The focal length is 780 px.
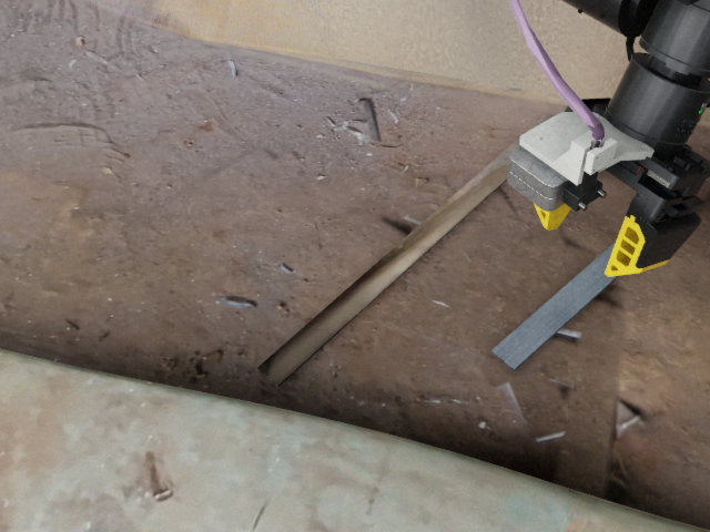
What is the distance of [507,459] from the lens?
1.821 ft

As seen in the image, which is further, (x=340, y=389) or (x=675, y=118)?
(x=340, y=389)

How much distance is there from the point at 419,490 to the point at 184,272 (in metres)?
0.297

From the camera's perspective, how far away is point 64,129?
0.785 metres

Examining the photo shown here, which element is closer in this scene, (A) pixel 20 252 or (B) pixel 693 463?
(B) pixel 693 463

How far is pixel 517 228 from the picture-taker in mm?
678

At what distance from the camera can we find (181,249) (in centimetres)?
68.7

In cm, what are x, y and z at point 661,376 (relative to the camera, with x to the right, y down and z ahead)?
(23.3, 8.4, 58.6)

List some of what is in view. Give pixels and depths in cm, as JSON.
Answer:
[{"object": "grey metal strip", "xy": [553, 323], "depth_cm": 61.5}, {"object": "long thin brown bar", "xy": [286, 355], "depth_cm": 61.4}]

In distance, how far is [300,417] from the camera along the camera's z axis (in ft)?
1.714

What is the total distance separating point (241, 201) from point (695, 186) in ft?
1.279

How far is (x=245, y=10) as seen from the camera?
80.8 cm

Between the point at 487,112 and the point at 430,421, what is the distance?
0.334 meters

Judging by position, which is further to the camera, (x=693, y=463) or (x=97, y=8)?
(x=97, y=8)

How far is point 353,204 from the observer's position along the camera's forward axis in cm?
70.5

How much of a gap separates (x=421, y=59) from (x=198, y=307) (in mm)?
343

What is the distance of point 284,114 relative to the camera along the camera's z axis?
77.9 centimetres

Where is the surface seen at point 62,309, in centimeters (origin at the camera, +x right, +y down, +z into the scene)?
(-24.3, 3.6, 65.8)
